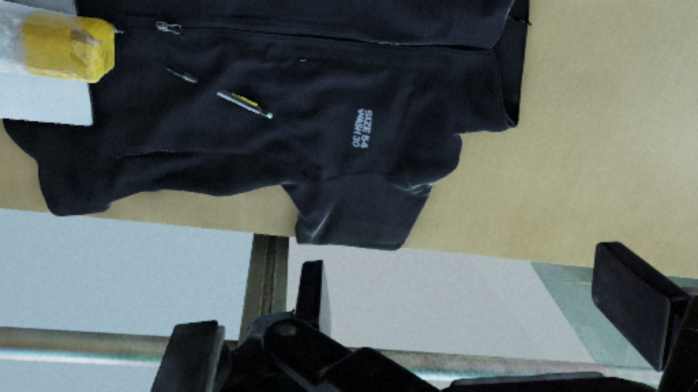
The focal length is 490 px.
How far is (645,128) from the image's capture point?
2.378 ft

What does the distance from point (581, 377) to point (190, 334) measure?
81 mm

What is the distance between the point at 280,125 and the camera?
0.651m

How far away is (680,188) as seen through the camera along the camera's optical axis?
0.785m

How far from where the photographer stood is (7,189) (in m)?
0.683

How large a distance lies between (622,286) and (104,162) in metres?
0.644

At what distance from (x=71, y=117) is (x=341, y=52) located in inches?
13.89

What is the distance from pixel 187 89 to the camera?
0.614 m

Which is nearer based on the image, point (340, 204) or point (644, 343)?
point (644, 343)

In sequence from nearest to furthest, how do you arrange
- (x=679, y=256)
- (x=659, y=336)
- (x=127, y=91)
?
(x=659, y=336), (x=127, y=91), (x=679, y=256)

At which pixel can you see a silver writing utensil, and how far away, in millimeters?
[232, 98], 621 millimeters

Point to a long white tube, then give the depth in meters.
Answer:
[92, 41], 0.523 meters

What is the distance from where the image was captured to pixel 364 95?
63.7cm

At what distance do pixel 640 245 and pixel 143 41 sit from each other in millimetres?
831

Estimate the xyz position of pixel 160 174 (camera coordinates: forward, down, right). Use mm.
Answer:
(661, -29, -255)

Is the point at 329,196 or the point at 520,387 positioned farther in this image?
the point at 329,196

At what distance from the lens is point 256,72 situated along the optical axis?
618 mm

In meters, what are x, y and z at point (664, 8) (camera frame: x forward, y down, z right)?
(0.639, -0.245, 0.412)

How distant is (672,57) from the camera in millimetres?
674
